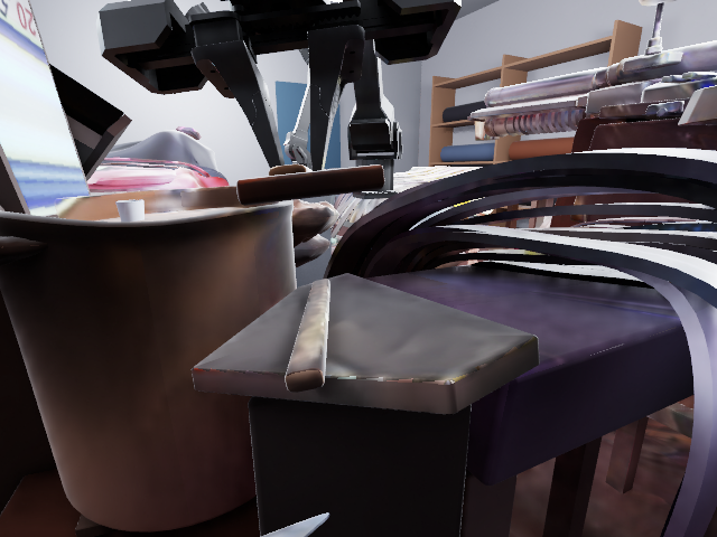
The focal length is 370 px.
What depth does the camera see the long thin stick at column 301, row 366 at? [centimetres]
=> about 13.6 cm
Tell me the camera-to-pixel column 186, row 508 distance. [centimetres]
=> about 26.3 cm
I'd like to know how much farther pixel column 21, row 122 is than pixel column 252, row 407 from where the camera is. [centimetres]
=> about 11.3 cm
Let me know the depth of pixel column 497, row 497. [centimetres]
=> about 24.3 cm
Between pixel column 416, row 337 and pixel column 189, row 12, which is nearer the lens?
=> pixel column 416, row 337
